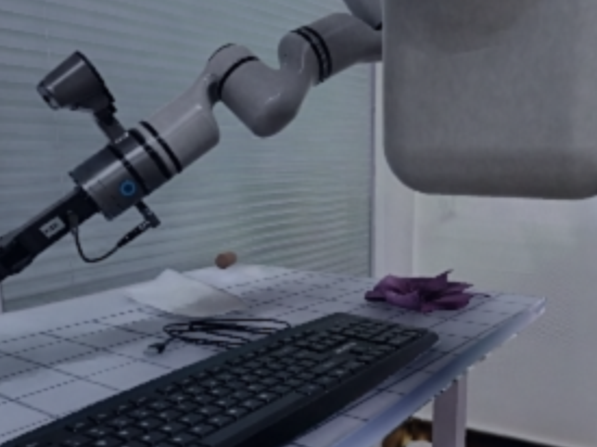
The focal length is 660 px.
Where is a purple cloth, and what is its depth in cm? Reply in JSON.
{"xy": [454, 300], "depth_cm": 96.5}
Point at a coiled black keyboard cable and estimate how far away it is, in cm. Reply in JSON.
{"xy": [226, 326], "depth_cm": 82.6}
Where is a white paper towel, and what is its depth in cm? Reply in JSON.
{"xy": [181, 289], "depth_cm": 98.5}
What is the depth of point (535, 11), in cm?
41.4
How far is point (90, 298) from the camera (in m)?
1.00
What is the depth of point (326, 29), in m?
0.69
